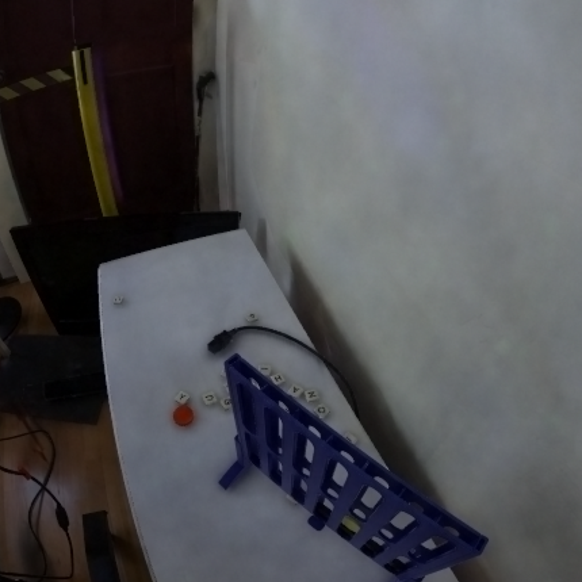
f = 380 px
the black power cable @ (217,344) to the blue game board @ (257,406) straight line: 32.1 cm.
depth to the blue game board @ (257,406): 32.2 cm.
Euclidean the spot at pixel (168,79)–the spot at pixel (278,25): 89.6 cm.
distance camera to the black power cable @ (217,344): 62.8 cm.
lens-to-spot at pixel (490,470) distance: 36.0 cm.
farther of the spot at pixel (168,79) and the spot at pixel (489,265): The spot at pixel (168,79).
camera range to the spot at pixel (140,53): 126.7 cm.
